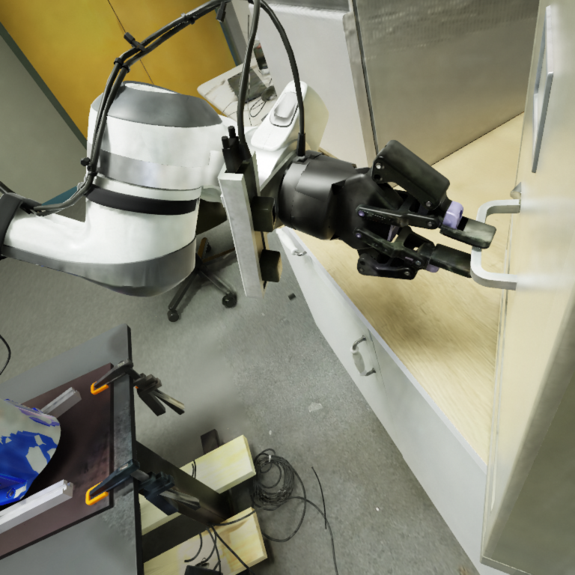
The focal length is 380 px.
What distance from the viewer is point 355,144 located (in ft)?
2.286

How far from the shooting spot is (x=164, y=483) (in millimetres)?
733

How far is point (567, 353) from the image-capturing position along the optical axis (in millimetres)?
95

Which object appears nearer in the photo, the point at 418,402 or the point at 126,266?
the point at 126,266

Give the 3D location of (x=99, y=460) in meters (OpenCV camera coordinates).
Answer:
(-0.359, 0.330, 0.724)

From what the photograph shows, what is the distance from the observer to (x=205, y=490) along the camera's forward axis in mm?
1153

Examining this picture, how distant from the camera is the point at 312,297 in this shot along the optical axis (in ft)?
4.052

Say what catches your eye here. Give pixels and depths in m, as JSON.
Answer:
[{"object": "office chair", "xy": [171, 314], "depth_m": 2.014}]

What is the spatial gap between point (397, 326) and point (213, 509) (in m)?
0.942

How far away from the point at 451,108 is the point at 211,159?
1.822 feet

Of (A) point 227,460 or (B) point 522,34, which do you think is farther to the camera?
(A) point 227,460

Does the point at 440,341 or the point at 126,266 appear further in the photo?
the point at 440,341

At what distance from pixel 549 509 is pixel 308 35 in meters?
0.704

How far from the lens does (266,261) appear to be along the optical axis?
1.101 ft

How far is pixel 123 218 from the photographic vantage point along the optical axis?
30.9cm

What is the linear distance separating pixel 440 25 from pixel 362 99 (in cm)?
16.2

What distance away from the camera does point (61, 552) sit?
0.641 meters

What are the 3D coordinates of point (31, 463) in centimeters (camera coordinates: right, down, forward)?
(-46.5, 32.0, 68.9)
